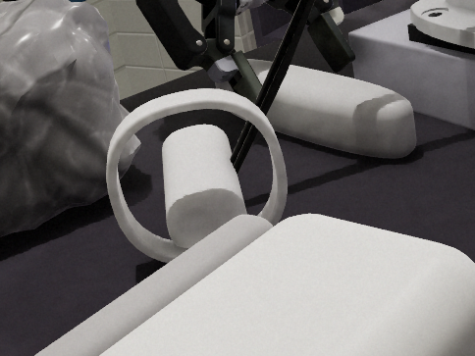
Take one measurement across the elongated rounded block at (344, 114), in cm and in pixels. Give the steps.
True span ~ 4.6 cm
Edge pixels: (336, 148), (354, 78)
Apparent span = sqrt((354 - 336)**2 + (148 - 78)**2) = 72 px
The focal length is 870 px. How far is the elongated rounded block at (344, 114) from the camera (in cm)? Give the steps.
Depth = focal length * true span / apparent span = 870 * 4.6 / 72 = 55.6 cm
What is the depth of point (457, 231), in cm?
42.5
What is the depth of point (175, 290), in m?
0.32
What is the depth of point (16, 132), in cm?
48.9
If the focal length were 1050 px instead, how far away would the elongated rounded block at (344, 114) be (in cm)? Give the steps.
Depth = focal length * true span / apparent span = 1050 * 4.6 / 72 = 67.1 cm
